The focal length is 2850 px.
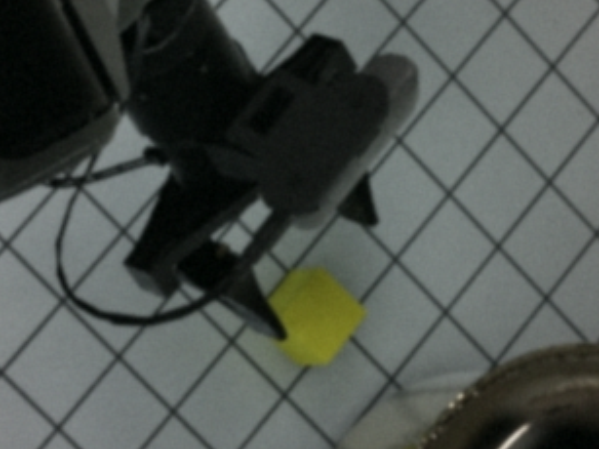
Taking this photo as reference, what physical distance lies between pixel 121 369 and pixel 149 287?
0.111 metres

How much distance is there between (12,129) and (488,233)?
0.575m

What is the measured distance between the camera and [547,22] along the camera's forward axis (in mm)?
1489

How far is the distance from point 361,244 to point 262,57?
4.21 inches

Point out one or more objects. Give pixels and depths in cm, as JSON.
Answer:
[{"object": "yellow block", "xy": [311, 307], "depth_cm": 138.0}]

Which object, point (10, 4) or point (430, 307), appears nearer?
point (10, 4)

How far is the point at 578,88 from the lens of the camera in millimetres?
1495

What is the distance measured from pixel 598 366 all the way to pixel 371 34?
217mm

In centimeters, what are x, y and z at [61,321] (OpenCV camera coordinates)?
(-11.4, 4.6, 136.0)

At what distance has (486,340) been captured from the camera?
146.1 cm

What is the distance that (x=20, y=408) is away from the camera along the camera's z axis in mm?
1347

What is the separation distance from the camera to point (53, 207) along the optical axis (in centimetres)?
136.2

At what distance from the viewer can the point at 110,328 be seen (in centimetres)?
137.0

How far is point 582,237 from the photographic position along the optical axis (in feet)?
4.888

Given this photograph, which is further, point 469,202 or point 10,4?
point 469,202

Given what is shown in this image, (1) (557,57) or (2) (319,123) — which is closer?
(2) (319,123)

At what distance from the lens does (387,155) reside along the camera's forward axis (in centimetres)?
144.3

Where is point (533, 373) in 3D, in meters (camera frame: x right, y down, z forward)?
(0.109, 0.070, 1.330)
